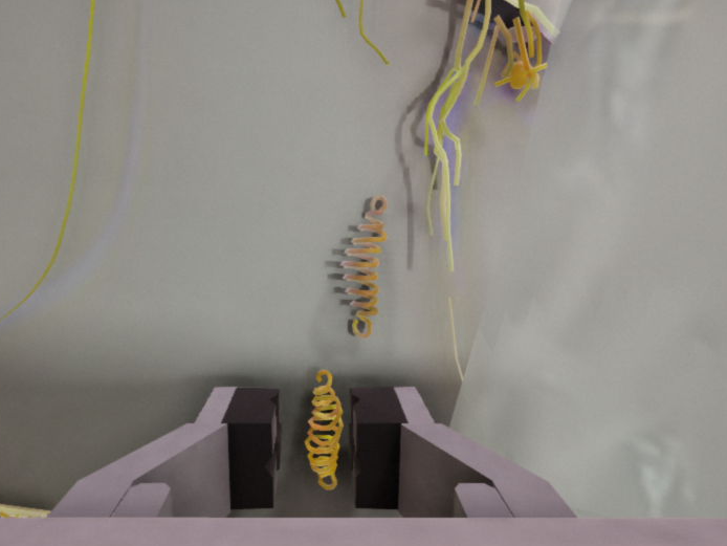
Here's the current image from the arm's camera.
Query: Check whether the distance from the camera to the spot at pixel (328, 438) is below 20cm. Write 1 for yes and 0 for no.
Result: 1
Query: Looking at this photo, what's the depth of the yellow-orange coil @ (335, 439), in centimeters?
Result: Its depth is about 9.4cm.
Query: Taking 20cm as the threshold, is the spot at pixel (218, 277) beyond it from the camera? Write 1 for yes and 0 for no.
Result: 0
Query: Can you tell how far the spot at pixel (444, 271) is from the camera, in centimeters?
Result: Looks like 9.6cm.
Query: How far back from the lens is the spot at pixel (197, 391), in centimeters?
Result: About 9.5cm.
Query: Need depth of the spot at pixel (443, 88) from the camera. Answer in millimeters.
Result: 83mm, roughly.
